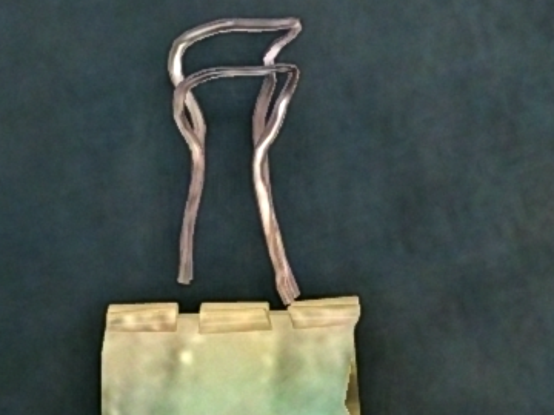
Does the yellow binder clip seen at (182,389) lie beyond 4 inches of the camera? Write 1 for yes and 0 for no. 1
Say the depth of the surface at (394,265). A rough figure will do. approx. 7 inches
What distance is the surface at (513,166) from the camera at? A rough figure will do. approx. 6 inches
What depth does the camera see the surface at (511,351) at? A rough figure will do. approx. 7 inches
